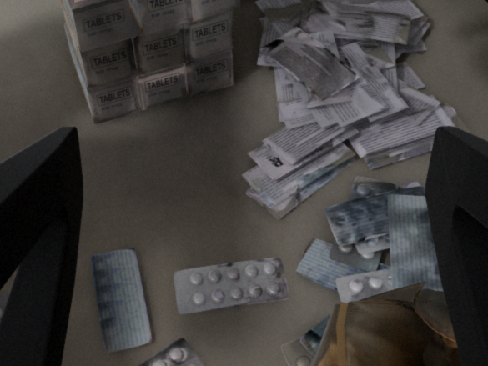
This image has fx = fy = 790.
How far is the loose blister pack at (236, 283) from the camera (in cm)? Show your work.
Physical size: about 7.9 cm
Edge pixels: (175, 292), (285, 277)
Apparent size = sqrt((285 - 175)^2 + (292 - 277)^2) = 111 px
Distance = focal length * physical size / apparent size = 790 * 7.9 / 111 = 56.2 cm
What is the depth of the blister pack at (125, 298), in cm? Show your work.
Physical size: about 3.3 cm
Edge pixels: (97, 304), (144, 295)
Apparent size = sqrt((144 - 97)^2 + (304 - 295)^2) = 48 px
Distance = focal length * physical size / apparent size = 790 * 3.3 / 48 = 54.3 cm
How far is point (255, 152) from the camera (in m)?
0.63
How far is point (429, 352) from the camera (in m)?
0.22
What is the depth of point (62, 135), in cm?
12.3
